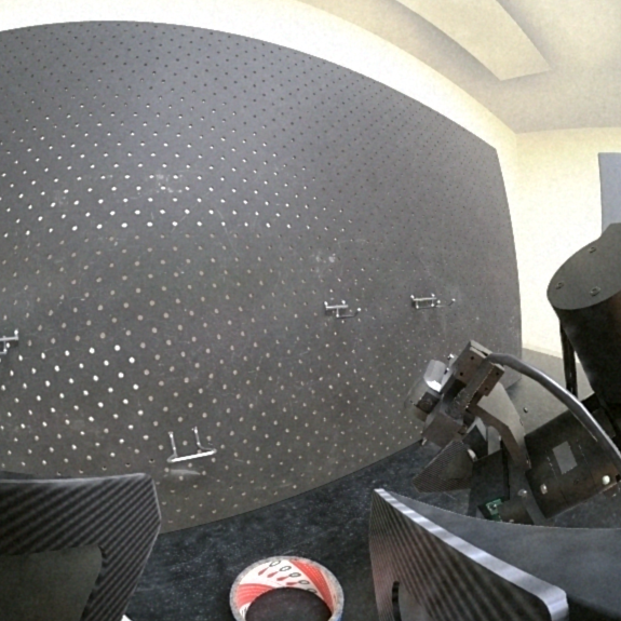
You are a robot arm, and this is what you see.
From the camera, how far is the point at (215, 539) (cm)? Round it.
Roughly 26 cm.
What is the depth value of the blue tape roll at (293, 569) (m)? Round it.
Depth: 0.20 m.
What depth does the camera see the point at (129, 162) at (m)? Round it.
It's 0.26 m away.
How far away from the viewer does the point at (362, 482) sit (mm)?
Depth: 364 mm.
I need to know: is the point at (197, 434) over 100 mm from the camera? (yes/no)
yes
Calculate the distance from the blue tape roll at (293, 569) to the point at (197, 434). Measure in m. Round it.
Estimated: 0.16 m.
